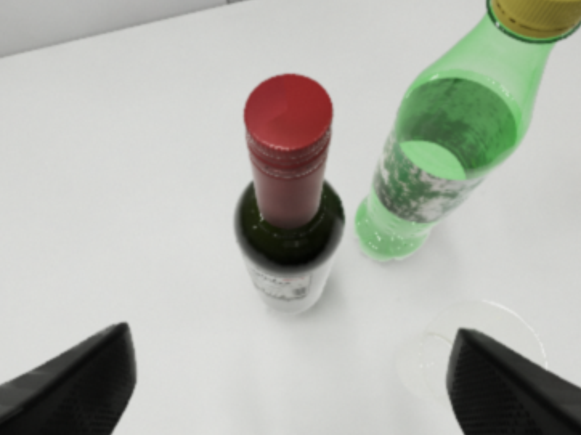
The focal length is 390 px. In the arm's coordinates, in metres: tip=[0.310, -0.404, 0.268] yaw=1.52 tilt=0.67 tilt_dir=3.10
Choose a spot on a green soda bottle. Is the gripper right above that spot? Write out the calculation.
Green soda bottle: at (485, 81)
Spot straight below the gripper: (288, 367)
Gap right in the picture ≈ 0.078 m
Gap up in the picture ≈ 0.108 m
Picture right, in the arm's axes = (cos(yaw), sin(yaw)) = (cos(1.52), sin(1.52)) = (0.051, 0.999)
Picture up, in the arm's axes = (-sin(yaw), cos(yaw)) = (-0.999, 0.051)
Move = gap right × picture right + gap up × picture up = 0.078 × (0.051, 0.999) + 0.108 × (-0.999, 0.051) = (-0.104, 0.083) m
Target = tip + move = (0.310, -0.404) + (-0.104, 0.083) = (0.206, -0.321) m
Length of the move = √((-0.104)² + 0.083²) = 0.133 m
Lined up (within 0.02 m)? 0.133 ≥ 0.02, so no
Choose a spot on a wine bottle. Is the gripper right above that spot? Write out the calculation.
Wine bottle: at (299, 225)
Spot straight below the gripper: (288, 367)
Gap right in the picture ≈ 0.005 m
Gap up in the picture ≈ 0.060 m
Picture right, in the arm's axes = (cos(yaw), sin(yaw)) = (cos(1.52), sin(1.52)) = (0.051, 0.999)
Picture up, in the arm's axes = (-sin(yaw), cos(yaw)) = (-0.999, 0.051)
Move = gap right × picture right + gap up × picture up = 0.005 × (0.051, 0.999) + 0.060 × (-0.999, 0.051) = (-0.060, 0.008) m
Target = tip + move = (0.310, -0.404) + (-0.060, 0.008) = (0.250, -0.396) m
Length of the move = √((-0.060)² + 0.008²) = 0.061 m
Lined up (within 0.02 m)? 0.061 ≥ 0.02, so no
